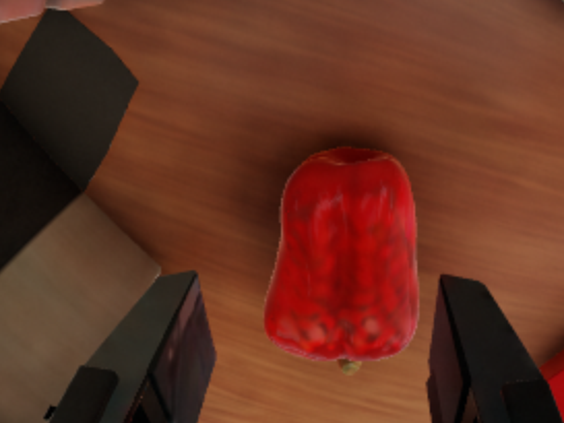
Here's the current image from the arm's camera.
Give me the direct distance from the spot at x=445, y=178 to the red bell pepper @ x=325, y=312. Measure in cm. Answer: 6
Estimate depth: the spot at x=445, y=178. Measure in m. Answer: 0.15
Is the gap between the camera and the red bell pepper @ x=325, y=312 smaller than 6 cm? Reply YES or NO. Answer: NO
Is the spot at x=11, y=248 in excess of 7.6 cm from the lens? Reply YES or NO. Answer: YES
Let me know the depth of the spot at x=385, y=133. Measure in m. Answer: 0.14
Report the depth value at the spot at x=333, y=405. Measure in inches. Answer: 8
